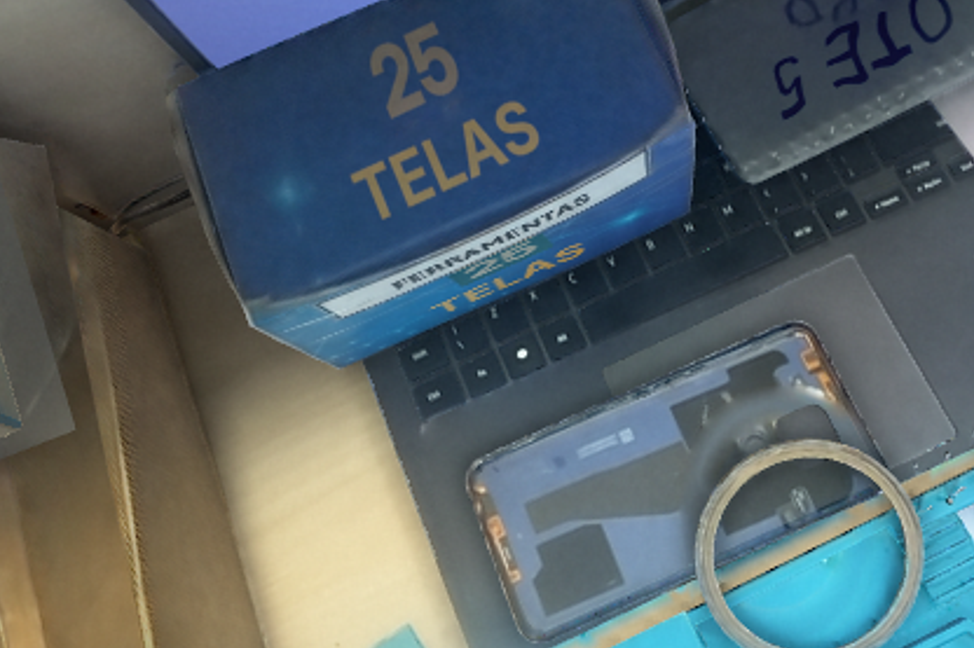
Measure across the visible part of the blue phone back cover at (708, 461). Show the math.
True span: about 16.2 cm
Opposite edges: (491, 559), (851, 398)
Span in the image = sqrt((851 - 491)^2 + (559 - 398)^2) = 394 px
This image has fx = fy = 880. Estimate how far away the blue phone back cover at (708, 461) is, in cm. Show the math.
Distance = focal length * true span / span in the image = 880 * 16.2 / 394 = 36.2 cm
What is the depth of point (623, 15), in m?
0.33
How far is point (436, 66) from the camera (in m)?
0.33
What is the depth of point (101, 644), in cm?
26.7
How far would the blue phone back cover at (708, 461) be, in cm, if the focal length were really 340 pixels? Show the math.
Distance = focal length * true span / span in the image = 340 * 16.2 / 394 = 14.0 cm
